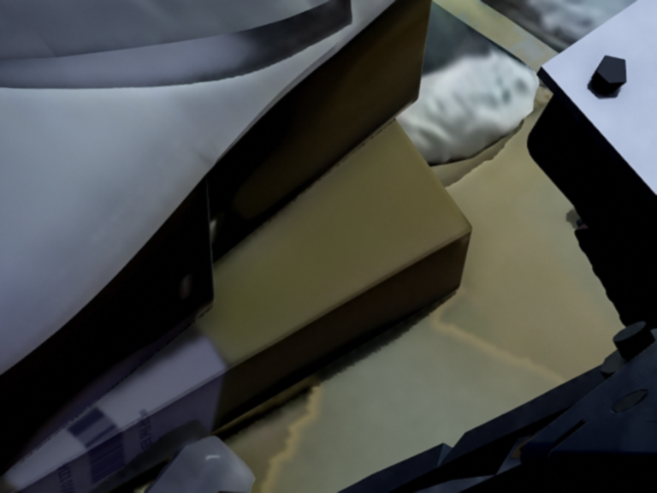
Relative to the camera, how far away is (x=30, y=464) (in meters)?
0.539

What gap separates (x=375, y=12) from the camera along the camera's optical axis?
493mm

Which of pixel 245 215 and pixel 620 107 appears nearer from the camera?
pixel 620 107

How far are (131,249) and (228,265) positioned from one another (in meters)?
0.102

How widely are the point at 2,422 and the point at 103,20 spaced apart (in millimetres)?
103

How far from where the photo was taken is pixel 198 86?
0.480 m

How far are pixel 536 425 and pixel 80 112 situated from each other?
0.791ft

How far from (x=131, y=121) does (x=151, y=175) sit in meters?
0.014

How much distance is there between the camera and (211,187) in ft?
1.705

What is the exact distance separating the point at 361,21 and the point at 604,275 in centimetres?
15.4

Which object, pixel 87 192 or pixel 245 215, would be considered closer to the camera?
pixel 87 192

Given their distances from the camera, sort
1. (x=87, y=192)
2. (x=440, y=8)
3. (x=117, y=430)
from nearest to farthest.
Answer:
(x=87, y=192), (x=117, y=430), (x=440, y=8)

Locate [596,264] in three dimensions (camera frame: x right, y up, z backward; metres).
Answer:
(0.044, -0.003, -0.353)

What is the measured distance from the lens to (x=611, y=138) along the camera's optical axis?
23.5 cm

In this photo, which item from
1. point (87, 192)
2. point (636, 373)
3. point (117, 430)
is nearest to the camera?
point (636, 373)

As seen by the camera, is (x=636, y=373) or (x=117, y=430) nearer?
(x=636, y=373)

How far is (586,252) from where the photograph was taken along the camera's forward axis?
0.353 meters

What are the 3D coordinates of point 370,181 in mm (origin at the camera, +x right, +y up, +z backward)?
(11, 18, -573)

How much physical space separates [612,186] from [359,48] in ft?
0.931

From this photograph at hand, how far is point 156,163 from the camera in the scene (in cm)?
47.0

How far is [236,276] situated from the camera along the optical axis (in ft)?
1.841

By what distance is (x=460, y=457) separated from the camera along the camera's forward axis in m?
0.256

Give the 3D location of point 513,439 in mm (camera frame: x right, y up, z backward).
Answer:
(22, -23, -254)
